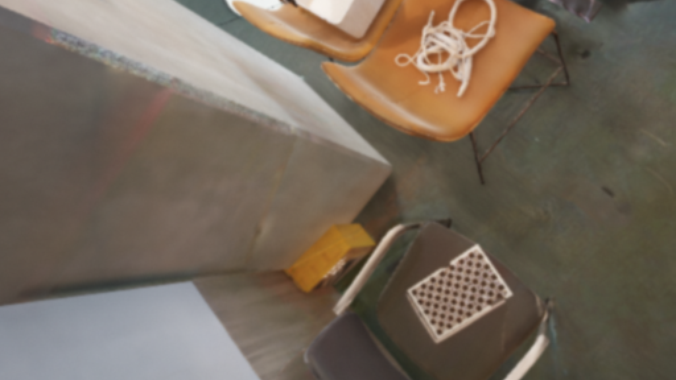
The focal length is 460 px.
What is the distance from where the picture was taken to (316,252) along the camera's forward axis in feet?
6.632

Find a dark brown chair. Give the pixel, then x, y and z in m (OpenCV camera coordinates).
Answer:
[507,322], at (0.552, 0.432, 1.493)

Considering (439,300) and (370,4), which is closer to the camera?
(370,4)

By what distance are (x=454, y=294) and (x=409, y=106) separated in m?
0.669

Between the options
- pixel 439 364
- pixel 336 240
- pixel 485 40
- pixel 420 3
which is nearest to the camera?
pixel 485 40

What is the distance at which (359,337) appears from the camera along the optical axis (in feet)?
4.935

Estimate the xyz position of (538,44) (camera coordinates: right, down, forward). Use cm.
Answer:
(55.2, -40.3, 126.5)

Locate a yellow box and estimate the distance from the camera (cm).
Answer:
(336,263), 197.5 cm

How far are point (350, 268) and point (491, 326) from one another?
844 mm

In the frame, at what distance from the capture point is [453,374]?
5.104 ft

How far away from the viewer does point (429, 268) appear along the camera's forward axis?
162.0 cm

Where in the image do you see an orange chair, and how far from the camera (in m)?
(285, 29), 1.362 m

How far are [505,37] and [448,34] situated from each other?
0.172 meters

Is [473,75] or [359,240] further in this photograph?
[359,240]

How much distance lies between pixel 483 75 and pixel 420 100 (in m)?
0.195

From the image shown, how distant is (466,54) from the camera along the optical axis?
52.85 inches

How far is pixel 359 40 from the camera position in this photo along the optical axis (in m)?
1.520

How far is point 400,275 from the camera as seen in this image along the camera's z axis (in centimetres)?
166.3

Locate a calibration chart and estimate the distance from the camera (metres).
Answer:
[454, 288], 1.577 metres

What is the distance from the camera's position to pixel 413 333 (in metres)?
1.630

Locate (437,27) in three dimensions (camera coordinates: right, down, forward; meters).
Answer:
(0.310, -0.506, 1.423)
